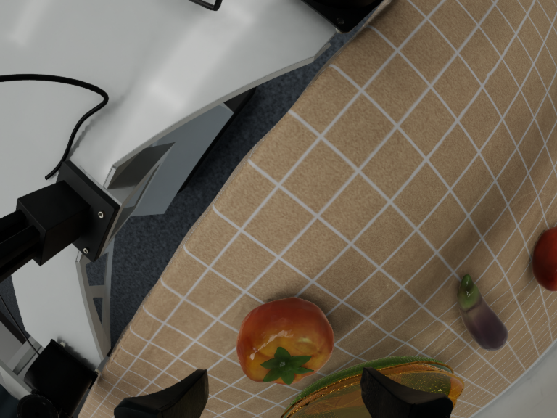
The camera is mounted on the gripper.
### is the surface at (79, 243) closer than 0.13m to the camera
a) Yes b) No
b

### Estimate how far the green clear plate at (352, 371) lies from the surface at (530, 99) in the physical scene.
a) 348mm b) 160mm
a

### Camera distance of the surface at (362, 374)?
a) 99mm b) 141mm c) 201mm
b

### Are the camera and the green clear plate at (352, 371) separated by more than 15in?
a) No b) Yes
a

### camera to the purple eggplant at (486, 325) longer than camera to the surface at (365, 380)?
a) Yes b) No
a

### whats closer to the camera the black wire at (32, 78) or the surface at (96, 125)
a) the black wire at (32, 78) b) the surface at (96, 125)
a

